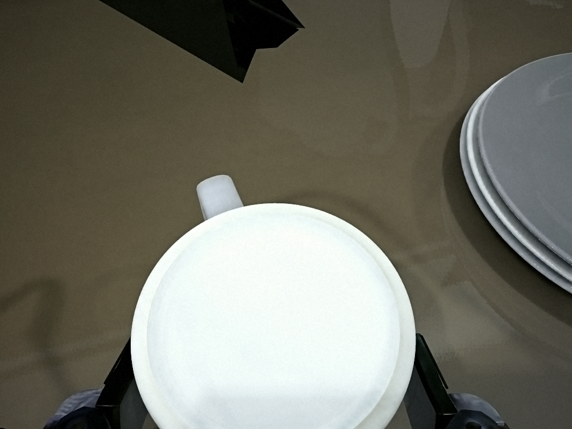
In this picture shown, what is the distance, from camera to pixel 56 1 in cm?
39.7

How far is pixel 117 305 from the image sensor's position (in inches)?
9.14

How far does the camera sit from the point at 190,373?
11.9 centimetres

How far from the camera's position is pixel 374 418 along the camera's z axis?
111 millimetres

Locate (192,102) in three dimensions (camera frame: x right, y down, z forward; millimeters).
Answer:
(-68, -82, 322)

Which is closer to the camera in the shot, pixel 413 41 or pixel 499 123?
pixel 499 123

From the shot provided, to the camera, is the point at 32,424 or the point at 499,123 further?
the point at 499,123

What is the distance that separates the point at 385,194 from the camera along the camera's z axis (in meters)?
0.28

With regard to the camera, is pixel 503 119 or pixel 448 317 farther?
pixel 503 119

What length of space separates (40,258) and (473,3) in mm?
406

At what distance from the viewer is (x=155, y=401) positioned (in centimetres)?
11.3

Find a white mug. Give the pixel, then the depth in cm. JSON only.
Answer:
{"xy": [228, 294], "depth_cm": 13.3}

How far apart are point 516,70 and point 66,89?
1.047ft

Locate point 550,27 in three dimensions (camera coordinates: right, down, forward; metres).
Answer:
(0.227, -0.161, 0.378)

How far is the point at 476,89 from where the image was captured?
0.33m

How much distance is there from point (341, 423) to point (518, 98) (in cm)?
24.9

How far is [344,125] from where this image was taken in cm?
30.9
